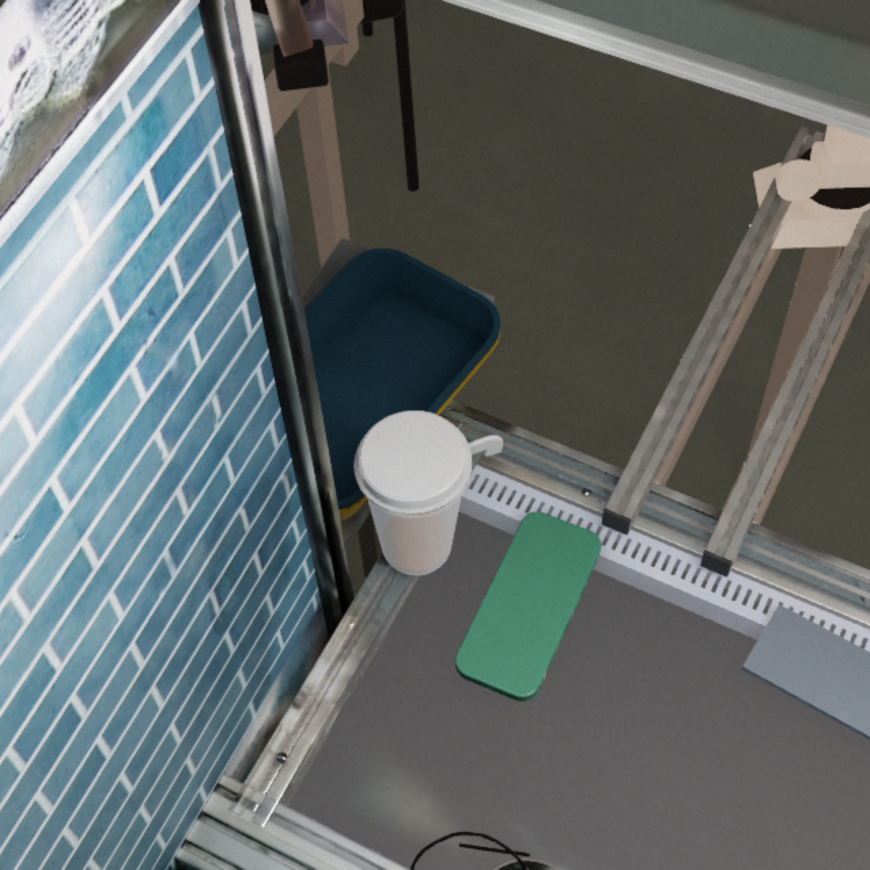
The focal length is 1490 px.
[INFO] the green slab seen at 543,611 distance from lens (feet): 5
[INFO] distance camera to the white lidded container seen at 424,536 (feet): 5
